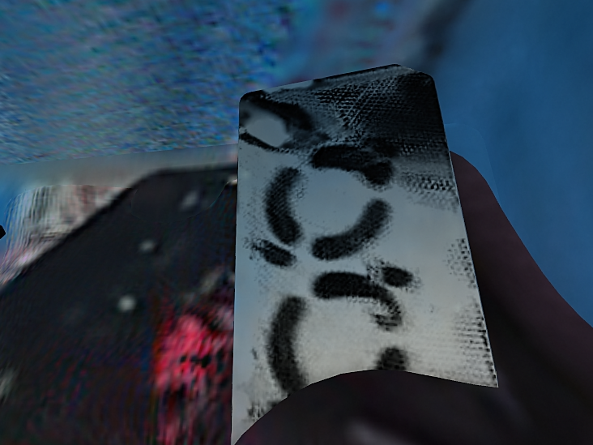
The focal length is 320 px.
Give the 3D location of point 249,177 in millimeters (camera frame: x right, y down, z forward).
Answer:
(-15, -14, 108)

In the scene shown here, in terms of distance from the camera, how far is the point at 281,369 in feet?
0.277

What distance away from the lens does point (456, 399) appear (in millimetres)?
69

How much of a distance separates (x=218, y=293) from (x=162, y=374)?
0.125 feet

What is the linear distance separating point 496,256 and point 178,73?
0.478ft

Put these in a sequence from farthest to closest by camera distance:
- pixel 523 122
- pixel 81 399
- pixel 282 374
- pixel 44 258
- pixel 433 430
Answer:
pixel 44 258 → pixel 523 122 → pixel 81 399 → pixel 282 374 → pixel 433 430

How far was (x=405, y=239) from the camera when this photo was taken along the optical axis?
87mm

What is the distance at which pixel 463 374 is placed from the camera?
7.2 centimetres

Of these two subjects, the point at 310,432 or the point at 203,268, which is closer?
the point at 310,432

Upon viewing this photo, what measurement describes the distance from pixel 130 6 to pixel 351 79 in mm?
82

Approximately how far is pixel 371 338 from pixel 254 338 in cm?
3.2

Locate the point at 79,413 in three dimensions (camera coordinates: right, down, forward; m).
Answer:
(-0.068, 0.061, 0.106)

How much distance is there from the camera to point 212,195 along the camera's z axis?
0.574 feet

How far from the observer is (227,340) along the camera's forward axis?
0.112m

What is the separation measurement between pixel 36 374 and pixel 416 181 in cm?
14.0

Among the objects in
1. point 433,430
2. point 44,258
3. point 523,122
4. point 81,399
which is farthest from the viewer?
point 44,258

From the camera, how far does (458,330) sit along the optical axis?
76mm

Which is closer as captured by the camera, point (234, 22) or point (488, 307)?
point (488, 307)

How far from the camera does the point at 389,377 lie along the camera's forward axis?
0.076 metres

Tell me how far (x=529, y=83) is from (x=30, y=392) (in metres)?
0.213

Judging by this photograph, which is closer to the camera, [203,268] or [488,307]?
[488,307]

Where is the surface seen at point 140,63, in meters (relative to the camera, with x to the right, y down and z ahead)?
(-0.063, -0.065, 0.142)

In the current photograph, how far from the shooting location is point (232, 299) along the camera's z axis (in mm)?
134
